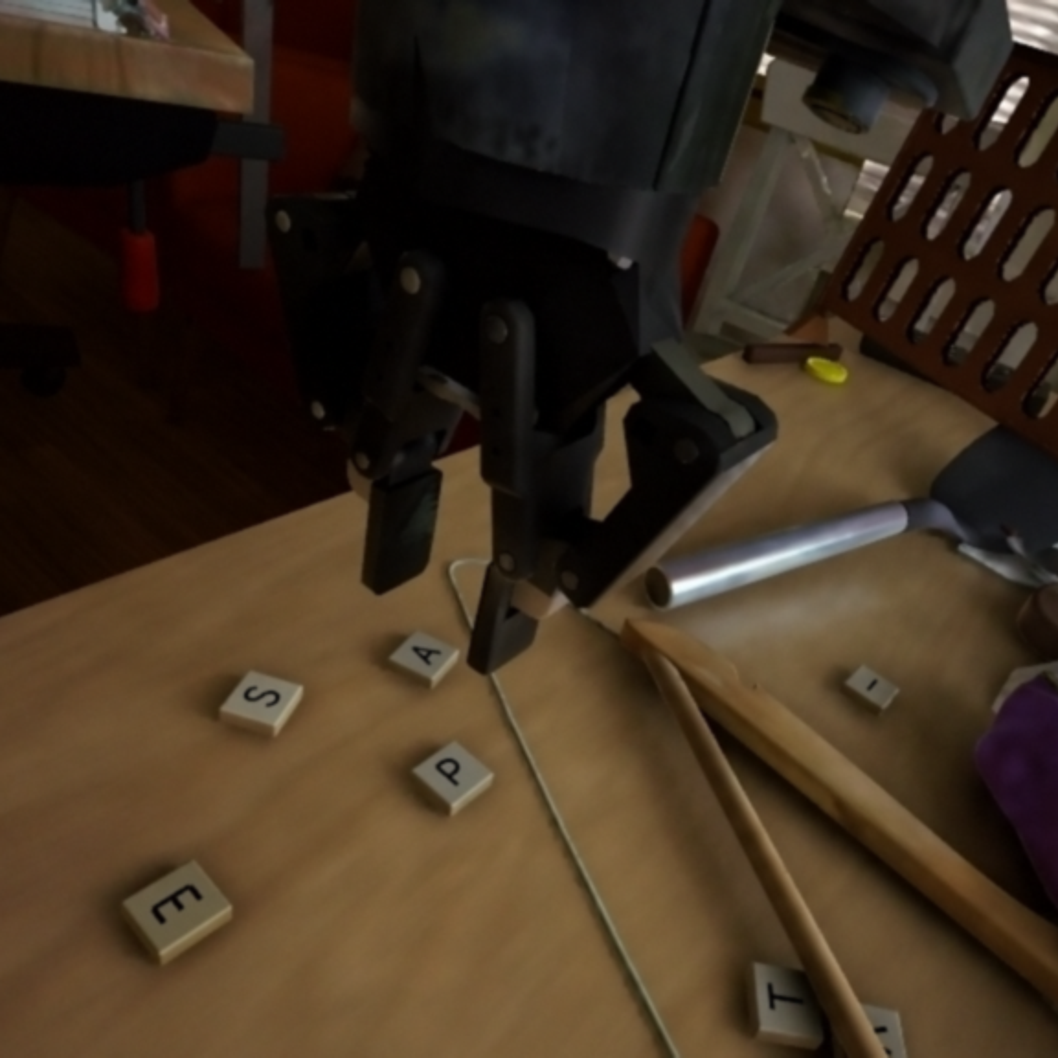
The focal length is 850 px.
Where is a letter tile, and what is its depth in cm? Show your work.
Location: (452, 779)
Edges: (430, 756), (472, 799)
Size in pixels = sqrt((472 - 430)^2 + (799 - 756)^2) = 60 px
True size: about 2.0 cm
Distance = focal length * true size / size in pixels = 850 * 2.0 / 60 = 28.3 cm
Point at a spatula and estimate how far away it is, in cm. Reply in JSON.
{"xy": [972, 480], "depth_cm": 53.2}
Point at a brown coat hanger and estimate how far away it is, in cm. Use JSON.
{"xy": [796, 752], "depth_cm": 30.3}
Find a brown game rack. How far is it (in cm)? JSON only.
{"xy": [1000, 160], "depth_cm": 56.2}
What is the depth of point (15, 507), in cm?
139.8
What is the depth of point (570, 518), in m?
0.21
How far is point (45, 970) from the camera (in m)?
0.20
